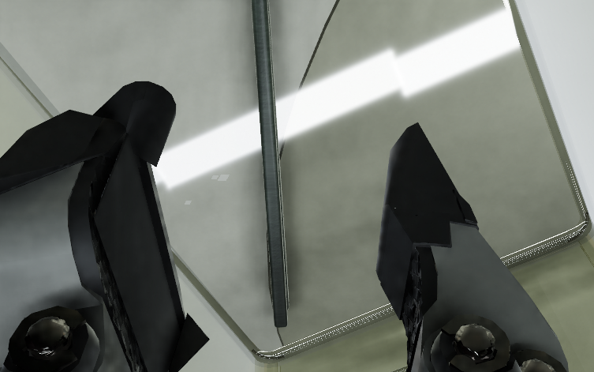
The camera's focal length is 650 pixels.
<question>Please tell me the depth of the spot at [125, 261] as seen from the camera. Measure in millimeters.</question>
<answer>I'd say 98 millimeters.</answer>
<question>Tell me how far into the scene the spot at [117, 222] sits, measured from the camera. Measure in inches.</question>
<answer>The camera is 3.6 inches from the spot at [117, 222].</answer>
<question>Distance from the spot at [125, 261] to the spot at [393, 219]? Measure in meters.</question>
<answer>It comes to 0.044 meters.</answer>
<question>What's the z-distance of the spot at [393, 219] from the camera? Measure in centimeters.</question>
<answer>The depth is 11.1 centimeters.</answer>
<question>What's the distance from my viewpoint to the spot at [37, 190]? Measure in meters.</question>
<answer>0.086 meters, roughly.</answer>
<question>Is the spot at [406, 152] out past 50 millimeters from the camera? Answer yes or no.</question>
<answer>Yes.</answer>
